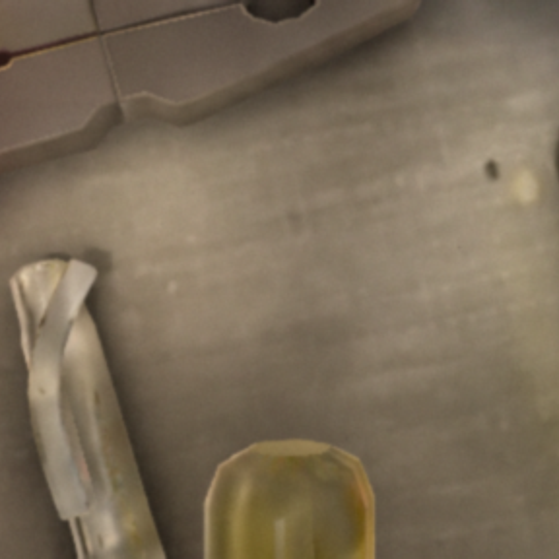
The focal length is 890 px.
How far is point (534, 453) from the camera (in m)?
0.164
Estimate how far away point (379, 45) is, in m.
0.169
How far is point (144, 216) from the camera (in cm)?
16.5
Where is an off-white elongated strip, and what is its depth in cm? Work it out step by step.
Location: (55, 344)
Opposite edges: (33, 426), (118, 405)
Apparent size = sqrt((118 - 33)^2 + (426 - 405)^2) = 88 px
Actual size: about 1.5 cm
Depth = focal length * actual size / apparent size = 890 * 1.5 / 88 = 15.2 cm
